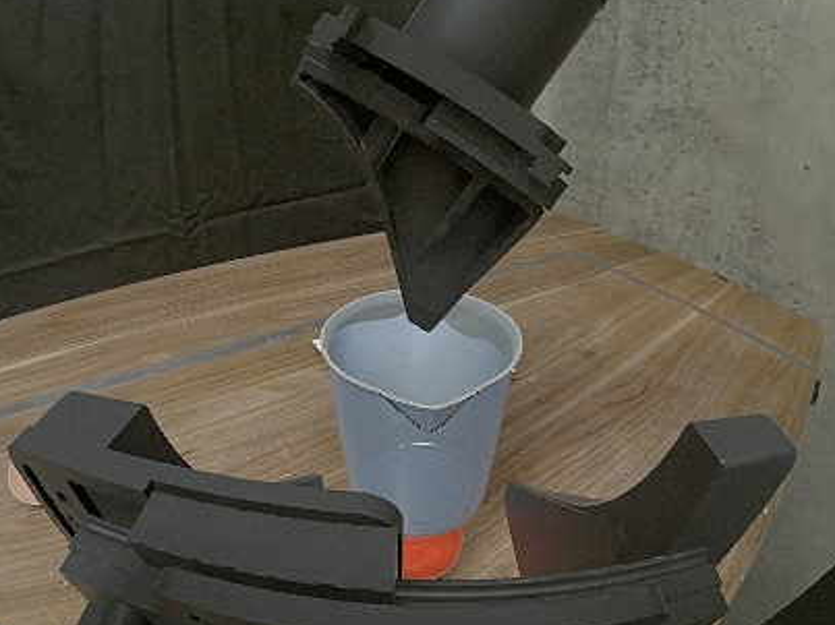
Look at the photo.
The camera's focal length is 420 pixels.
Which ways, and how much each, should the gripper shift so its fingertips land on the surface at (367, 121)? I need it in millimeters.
19 mm left, 132 mm up, 51 mm forward
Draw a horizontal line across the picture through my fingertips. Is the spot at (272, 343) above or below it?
above
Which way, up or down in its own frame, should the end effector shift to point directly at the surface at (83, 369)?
down
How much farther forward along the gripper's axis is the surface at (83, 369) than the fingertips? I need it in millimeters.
174 mm
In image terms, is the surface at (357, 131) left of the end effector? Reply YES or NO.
YES
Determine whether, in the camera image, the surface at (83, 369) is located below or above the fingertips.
above
